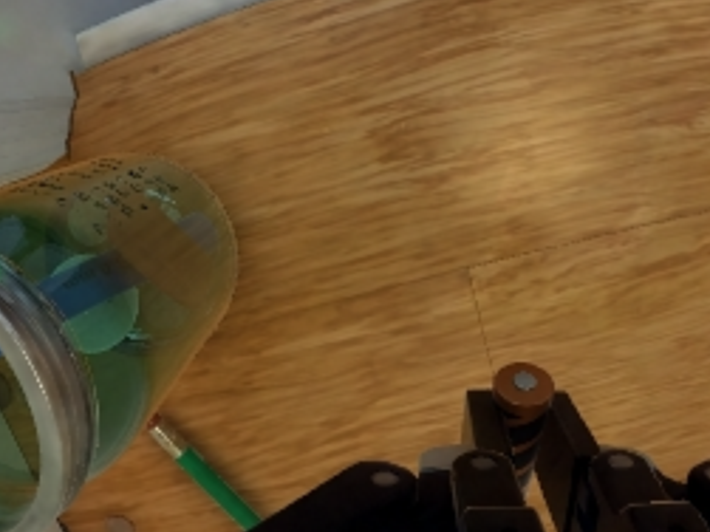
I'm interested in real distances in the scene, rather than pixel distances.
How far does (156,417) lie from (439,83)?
203 mm

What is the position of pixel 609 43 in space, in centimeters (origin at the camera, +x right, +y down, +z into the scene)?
(10.5, -9.6, 27.1)

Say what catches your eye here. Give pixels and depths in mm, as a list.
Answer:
- green jar (145, 236): 213 mm

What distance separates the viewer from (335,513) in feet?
0.34

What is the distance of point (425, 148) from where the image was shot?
289mm

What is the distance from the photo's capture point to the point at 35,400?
0.471 ft

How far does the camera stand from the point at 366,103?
0.941 feet

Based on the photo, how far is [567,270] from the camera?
29.7 centimetres

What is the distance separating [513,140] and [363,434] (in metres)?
0.15

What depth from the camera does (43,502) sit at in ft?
0.49

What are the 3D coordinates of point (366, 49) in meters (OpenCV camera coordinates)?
(0.004, -0.090, 0.281)

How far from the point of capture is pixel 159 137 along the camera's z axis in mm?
297

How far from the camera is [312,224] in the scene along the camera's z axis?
0.30m

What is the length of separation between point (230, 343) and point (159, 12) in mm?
156
